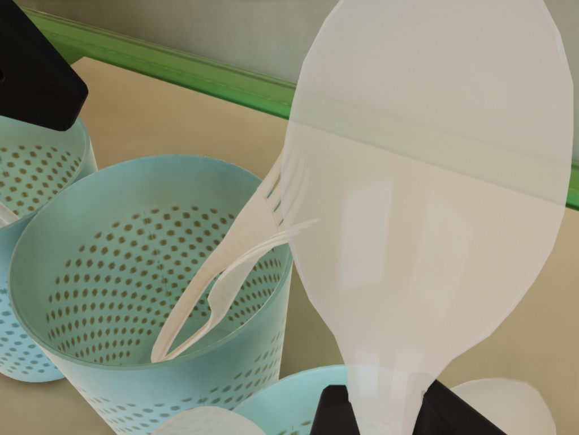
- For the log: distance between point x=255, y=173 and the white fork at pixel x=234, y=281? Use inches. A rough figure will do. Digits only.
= 7
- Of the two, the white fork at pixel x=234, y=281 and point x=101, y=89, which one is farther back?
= point x=101, y=89
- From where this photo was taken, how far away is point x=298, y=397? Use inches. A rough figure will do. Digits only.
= 6
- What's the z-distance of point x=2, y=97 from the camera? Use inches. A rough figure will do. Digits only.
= 5
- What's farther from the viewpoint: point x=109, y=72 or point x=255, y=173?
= point x=109, y=72
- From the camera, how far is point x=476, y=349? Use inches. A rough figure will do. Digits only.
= 11
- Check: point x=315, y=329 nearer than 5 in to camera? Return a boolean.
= False
